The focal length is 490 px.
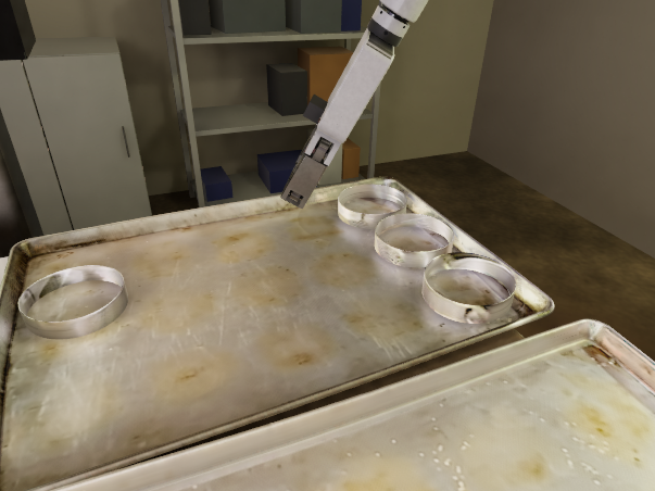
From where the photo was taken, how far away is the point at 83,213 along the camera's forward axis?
93.93 inches

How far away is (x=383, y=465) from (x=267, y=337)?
0.755 feet

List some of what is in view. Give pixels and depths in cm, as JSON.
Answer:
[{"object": "ring mold", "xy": [68, 332], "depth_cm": 59.7}]

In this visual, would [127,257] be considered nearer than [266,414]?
No

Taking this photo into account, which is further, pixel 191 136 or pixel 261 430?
pixel 191 136

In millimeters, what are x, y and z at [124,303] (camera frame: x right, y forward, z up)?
(-267, 649, -77)

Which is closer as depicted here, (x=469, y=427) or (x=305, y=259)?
(x=469, y=427)

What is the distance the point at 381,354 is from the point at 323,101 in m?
0.360

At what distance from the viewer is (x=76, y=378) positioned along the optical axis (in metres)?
0.547

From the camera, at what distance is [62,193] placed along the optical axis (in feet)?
7.630

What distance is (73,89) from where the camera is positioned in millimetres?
2115

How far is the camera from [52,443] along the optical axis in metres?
0.476

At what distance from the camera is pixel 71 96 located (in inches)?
83.60

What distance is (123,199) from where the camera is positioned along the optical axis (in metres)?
2.425

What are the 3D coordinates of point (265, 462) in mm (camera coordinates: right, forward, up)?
(-55, 433, -193)

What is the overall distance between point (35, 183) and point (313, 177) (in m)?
2.046

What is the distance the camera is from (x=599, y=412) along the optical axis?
472mm

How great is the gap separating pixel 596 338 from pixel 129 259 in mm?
649
